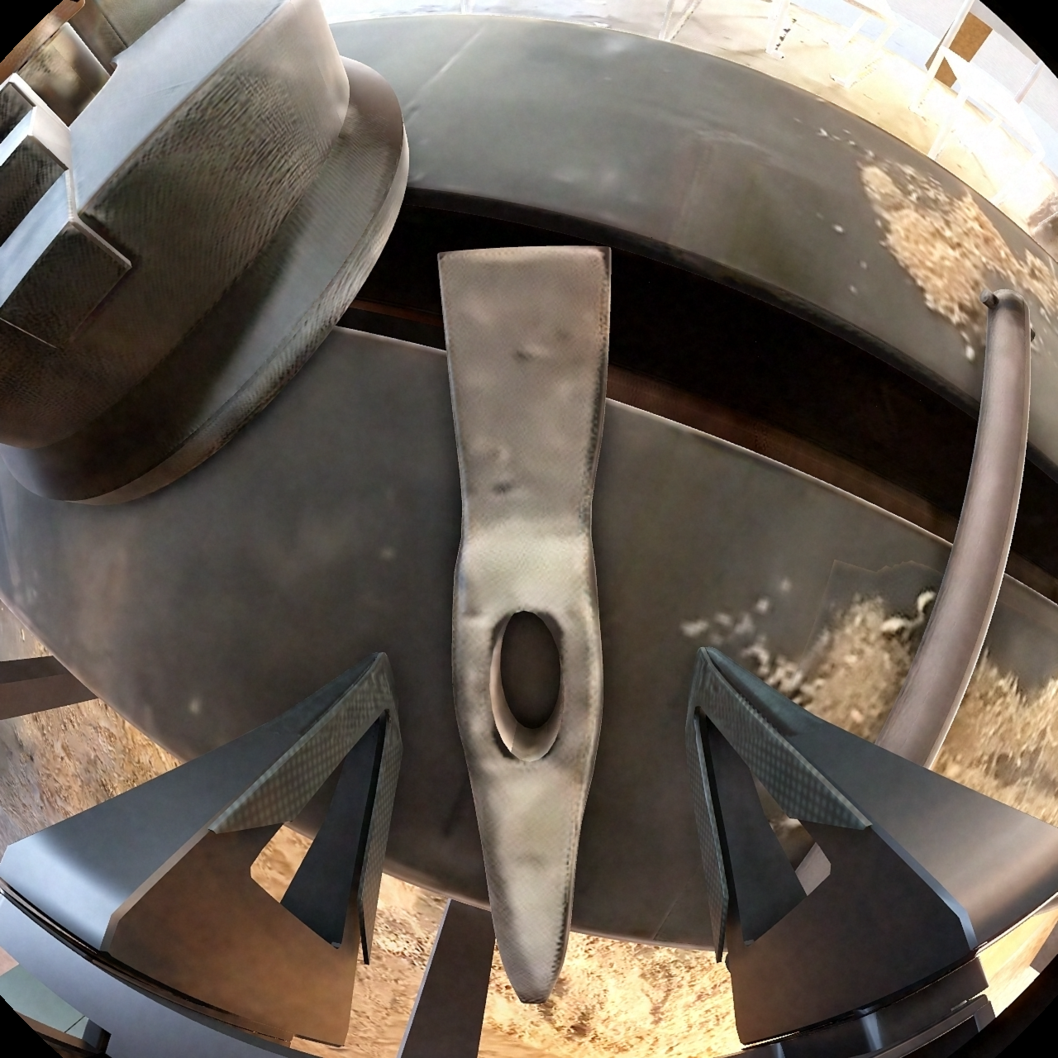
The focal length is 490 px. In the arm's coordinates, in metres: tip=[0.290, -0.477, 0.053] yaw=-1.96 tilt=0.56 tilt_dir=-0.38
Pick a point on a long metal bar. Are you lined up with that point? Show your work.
Long metal bar: at (990, 482)
Where the gripper would land: (540, 666)
Offset right in the picture ≈ 0.134 m
Offset up in the picture ≈ 0.043 m
Picture right, in the arm's axes = (cos(yaw), sin(yaw)) = (cos(-1.96), sin(-1.96)) = (-0.379, -0.925)
Picture up, in the arm's axes = (-sin(yaw), cos(yaw)) = (0.925, -0.379)
Move = offset right * picture right + offset up * picture up = 0.134 * (-0.379, -0.925) + 0.043 * (0.925, -0.379) = (-0.011, -0.140) m
Goal = tip + move = (0.290, -0.477) + (-0.011, -0.140) = (0.279, -0.617) m
Distance to move = sqrt((-0.011)^2 + (-0.140)^2) = 0.140 m
Lined up (within 0.02 m)? 0.140 >= 0.02, so no
